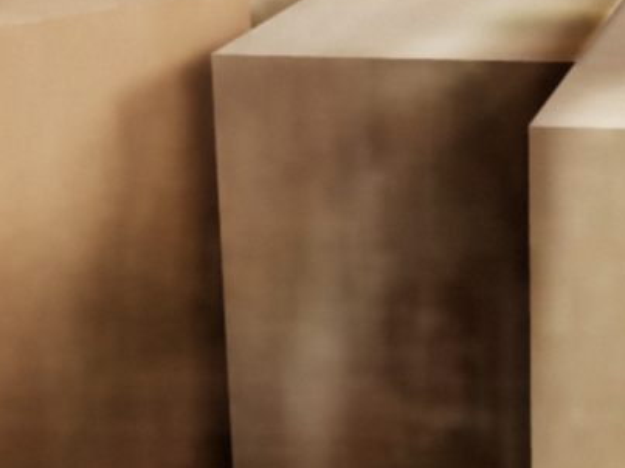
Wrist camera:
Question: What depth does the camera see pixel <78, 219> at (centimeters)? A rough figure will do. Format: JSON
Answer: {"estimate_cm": 15}

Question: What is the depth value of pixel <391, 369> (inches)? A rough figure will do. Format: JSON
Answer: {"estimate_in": 6}

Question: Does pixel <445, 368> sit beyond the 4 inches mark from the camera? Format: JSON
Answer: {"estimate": true}

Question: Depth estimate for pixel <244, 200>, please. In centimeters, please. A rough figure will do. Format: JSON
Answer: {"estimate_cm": 15}

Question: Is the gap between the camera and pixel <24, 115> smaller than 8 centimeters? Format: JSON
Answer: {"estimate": false}

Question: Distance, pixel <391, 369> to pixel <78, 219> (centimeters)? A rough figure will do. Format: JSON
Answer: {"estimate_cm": 2}

